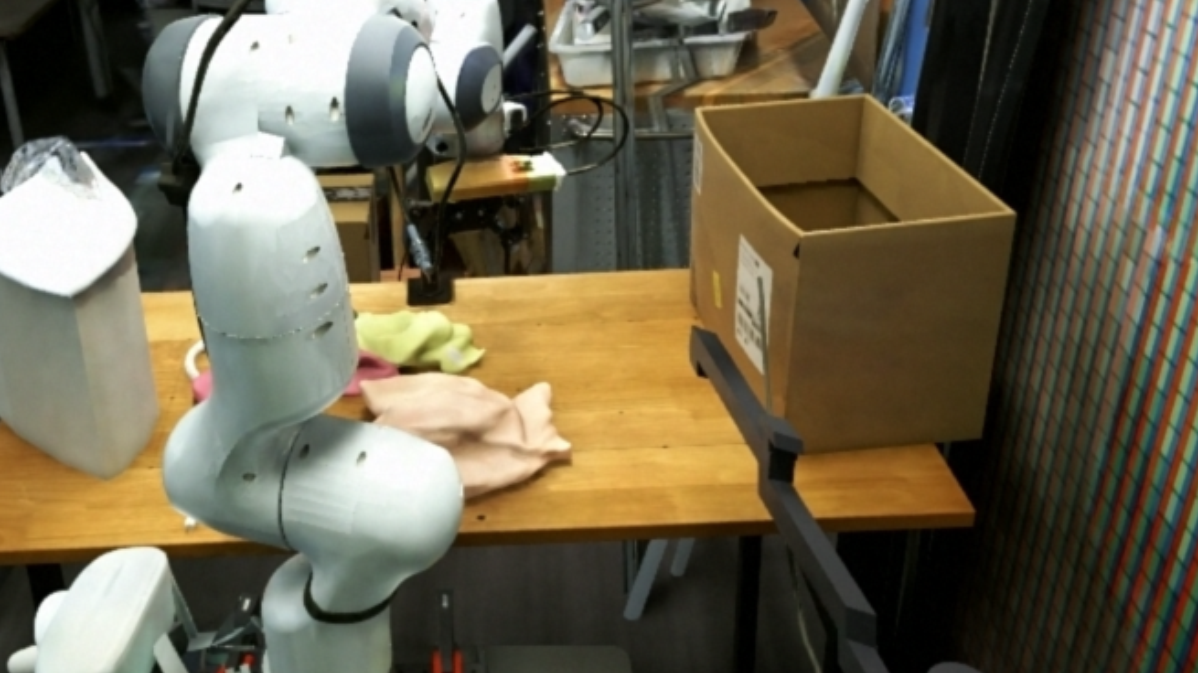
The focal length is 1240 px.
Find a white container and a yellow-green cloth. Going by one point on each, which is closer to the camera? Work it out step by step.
White container: pixel (48, 222), depth ~ 153.8 cm
Yellow-green cloth: pixel (395, 330), depth ~ 175.5 cm
Depths: 153.8 < 175.5
Closer: white container
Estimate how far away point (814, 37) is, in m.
2.704
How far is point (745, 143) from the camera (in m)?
1.763
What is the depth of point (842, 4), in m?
2.808
